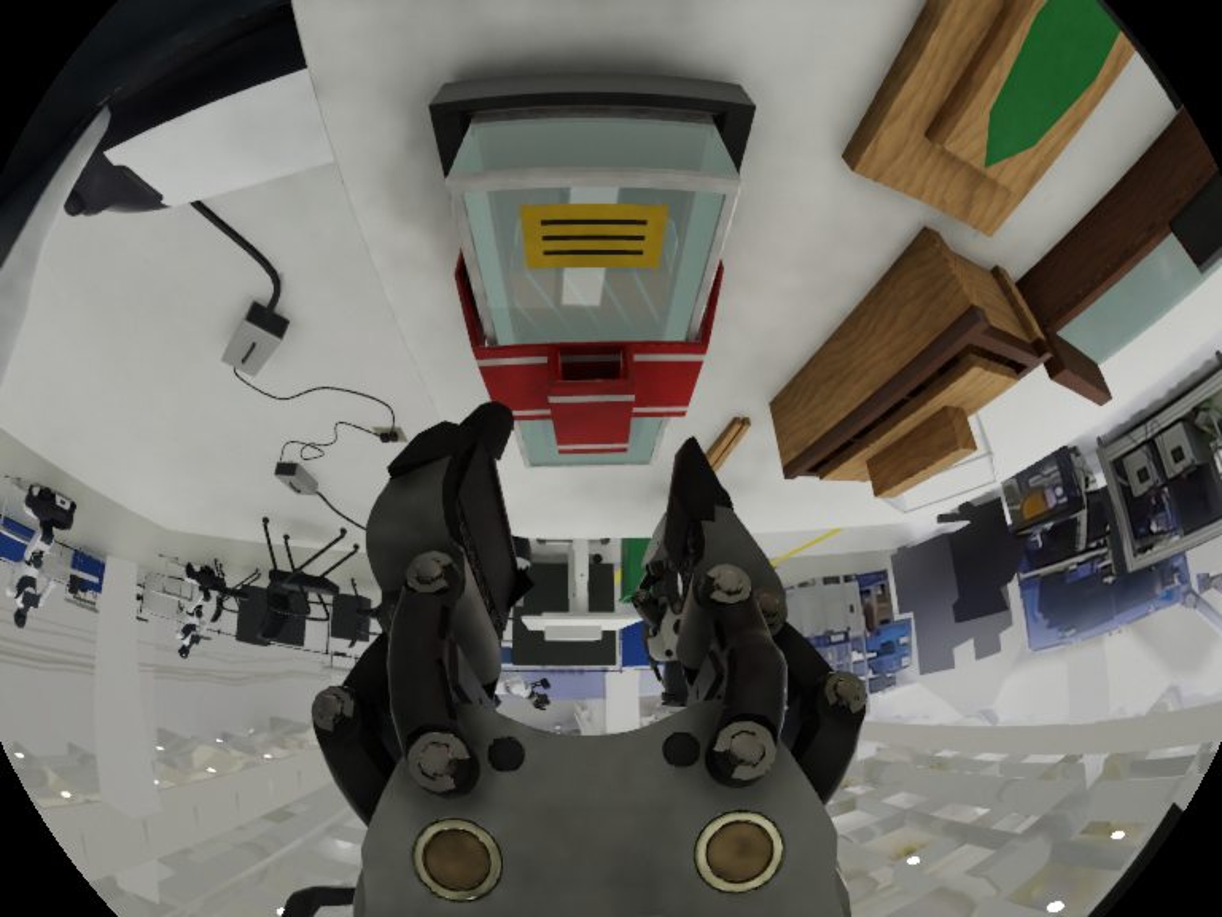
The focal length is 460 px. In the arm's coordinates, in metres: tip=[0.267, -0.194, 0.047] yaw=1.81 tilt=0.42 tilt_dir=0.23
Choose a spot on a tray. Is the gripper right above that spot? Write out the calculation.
Tray: at (696, 94)
Going straight down, the gripper lands at: (592, 430)
Offset right in the image ~ 0.026 m
Offset up in the image ~ 0.078 m
Image right, in the arm's axes = (cos(yaw), sin(yaw)) = (cos(1.81), sin(1.81)) = (-0.237, 0.972)
Image up, in the arm's axes = (-sin(yaw), cos(yaw)) = (-0.972, -0.237)
Move = offset right * image right + offset up * image up = 0.026 * (-0.237, 0.972) + 0.078 * (-0.972, -0.237) = (-0.082, 0.007) m
Target = tip + move = (0.267, -0.194) + (-0.082, 0.007) = (0.185, -0.187) m
Distance to move = sqrt((-0.082)**2 + 0.007**2) = 0.082 m
Lined up (within 0.02 m)? 0.082 >= 0.02, so no
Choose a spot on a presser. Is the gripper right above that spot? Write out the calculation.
Presser: at (931, 432)
Going straight down, the gripper lands at: (592, 430)
Offset right in the image ~ 0.138 m
Offset up in the image ~ -0.017 m
Image right, in the arm's axes = (cos(yaw), sin(yaw)) = (cos(1.81), sin(1.81)) = (-0.237, 0.972)
Image up, in the arm's axes = (-sin(yaw), cos(yaw)) = (-0.972, -0.237)
Move = offset right * image right + offset up * image up = 0.138 * (-0.237, 0.972) + (-0.017) * (-0.972, -0.237) = (-0.016, 0.138) m
Target = tip + move = (0.267, -0.194) + (-0.016, 0.138) = (0.251, -0.056) m
Distance to move = sqrt((-0.016)**2 + 0.138**2) = 0.139 m
Lined up (within 0.02 m)? 0.139 >= 0.02, so no
